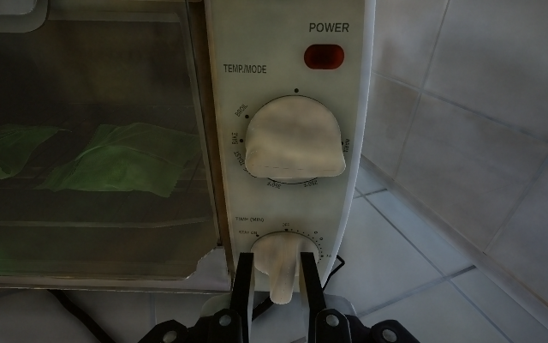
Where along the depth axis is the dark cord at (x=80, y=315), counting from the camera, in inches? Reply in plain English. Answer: In this image, the depth of the dark cord at (x=80, y=315) is roughly 7.4 in.
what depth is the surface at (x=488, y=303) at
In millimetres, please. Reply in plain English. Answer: The surface at (x=488, y=303) has a depth from the camera of 204 mm.
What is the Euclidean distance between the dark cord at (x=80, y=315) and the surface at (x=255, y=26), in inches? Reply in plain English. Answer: As the crow flies, the dark cord at (x=80, y=315) to the surface at (x=255, y=26) is 8.5 in.
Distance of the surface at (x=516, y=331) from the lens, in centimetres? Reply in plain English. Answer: Seen from the camera, the surface at (x=516, y=331) lies at a depth of 18.8 cm.
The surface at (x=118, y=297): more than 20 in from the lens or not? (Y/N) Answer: N
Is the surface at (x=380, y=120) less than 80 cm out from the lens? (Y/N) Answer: Y
